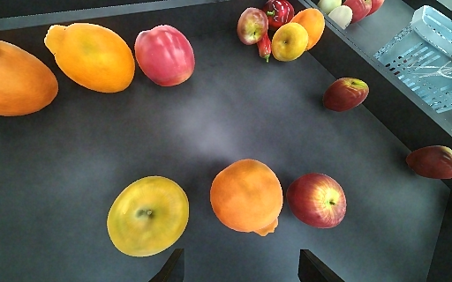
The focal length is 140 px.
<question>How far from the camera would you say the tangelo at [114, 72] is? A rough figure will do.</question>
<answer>In camera coordinates, the tangelo at [114, 72] has a depth of 0.21 m.</answer>
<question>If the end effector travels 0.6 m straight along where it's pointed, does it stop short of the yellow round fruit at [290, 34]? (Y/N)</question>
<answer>N</answer>
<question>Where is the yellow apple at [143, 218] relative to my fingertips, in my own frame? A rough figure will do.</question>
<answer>From the current fingertip position, the yellow apple at [143, 218] is reached by moving 0.10 m left, 0.01 m up and 0.04 m forward.</answer>
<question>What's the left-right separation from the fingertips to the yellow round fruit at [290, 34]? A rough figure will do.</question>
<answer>Lining my fingers up with the yellow round fruit at [290, 34] takes a sideways move of 0.14 m right.</answer>
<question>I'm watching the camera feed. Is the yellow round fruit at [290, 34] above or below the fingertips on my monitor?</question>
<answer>The yellow round fruit at [290, 34] appears above the fingertips in the shot.</answer>
